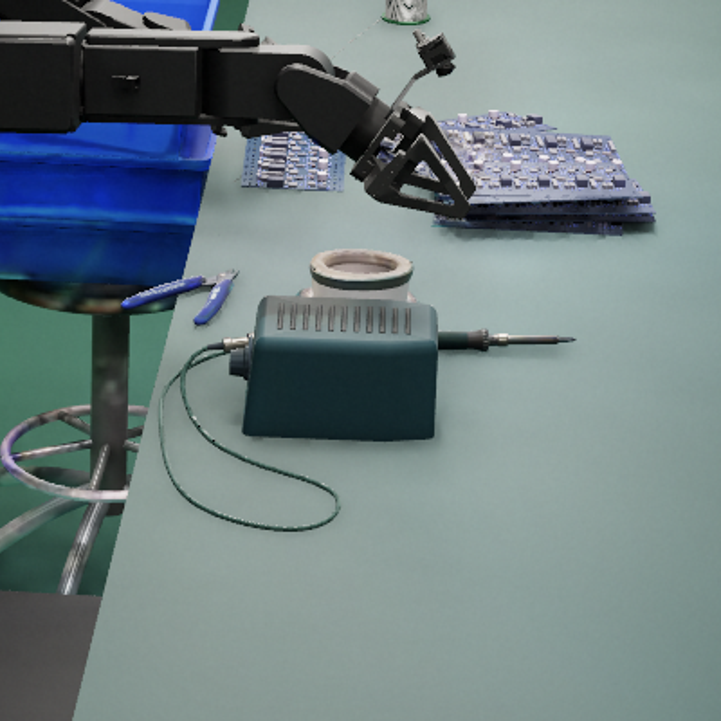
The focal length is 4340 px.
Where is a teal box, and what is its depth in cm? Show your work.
Position in the image: (330, 366)
Edges: (229, 364), (437, 372)
Apparent span = sqrt((437 - 229)^2 + (372 - 364)^2) = 208 px
Physical span: about 18.2 cm
Distance = focal length * physical span / apparent span = 4340 * 18.2 / 208 = 379.8 cm
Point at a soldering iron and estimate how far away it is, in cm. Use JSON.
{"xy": [478, 343], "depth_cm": 393.9}
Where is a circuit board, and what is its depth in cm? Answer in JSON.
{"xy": [561, 177], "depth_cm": 429.4}
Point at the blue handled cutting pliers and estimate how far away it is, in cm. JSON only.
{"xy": [217, 294], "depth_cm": 403.4}
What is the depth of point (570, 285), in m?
4.124
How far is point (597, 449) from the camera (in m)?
3.734
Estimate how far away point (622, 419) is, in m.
3.804
